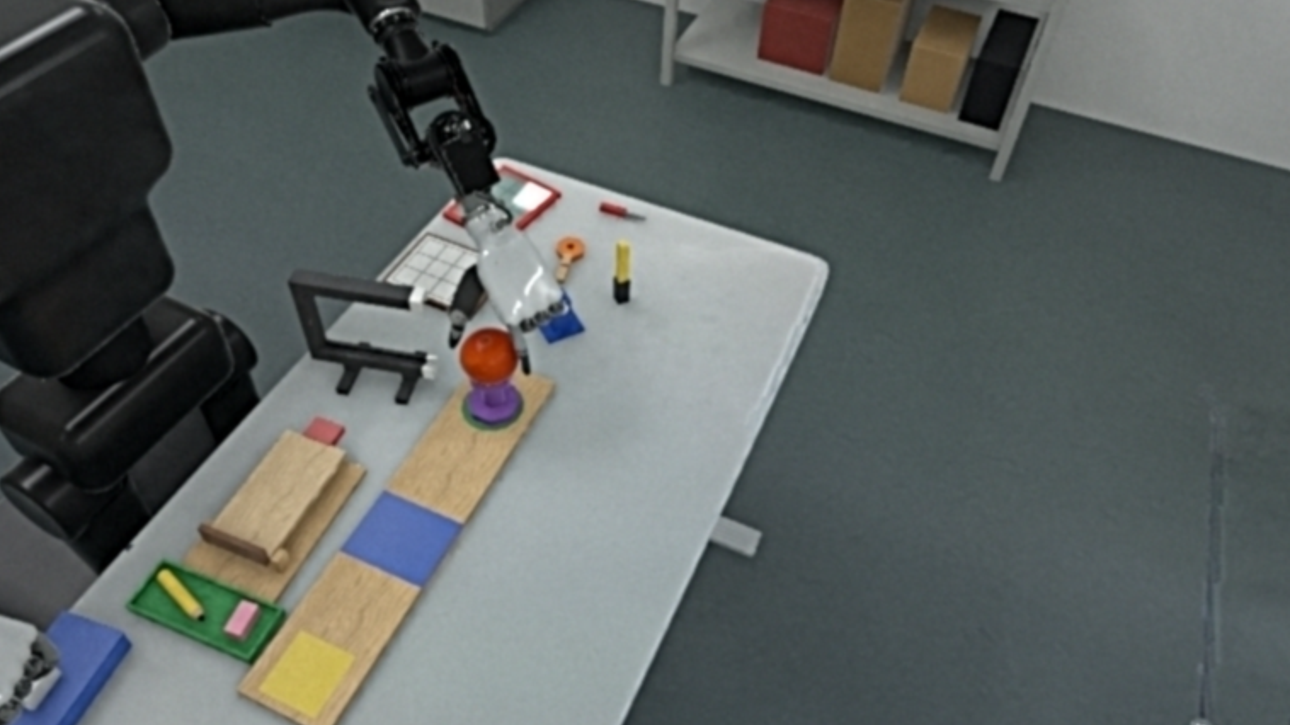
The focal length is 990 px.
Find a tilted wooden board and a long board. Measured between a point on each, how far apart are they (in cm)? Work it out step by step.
Tilted wooden board: pixel (213, 572), depth ~ 110.3 cm
Long board: pixel (308, 678), depth ~ 102.2 cm
Gap across the image ~ 15.9 cm
Depth gap = 110.3 - 102.2 = 8.1 cm
Total distance = sqrt(gap across the image**2 + depth gap**2) = sqrt(15.9**2 + 8.1**2) = 17.8 cm
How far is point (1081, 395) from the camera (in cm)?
221.1
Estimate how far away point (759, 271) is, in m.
1.480
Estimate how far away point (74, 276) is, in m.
1.123
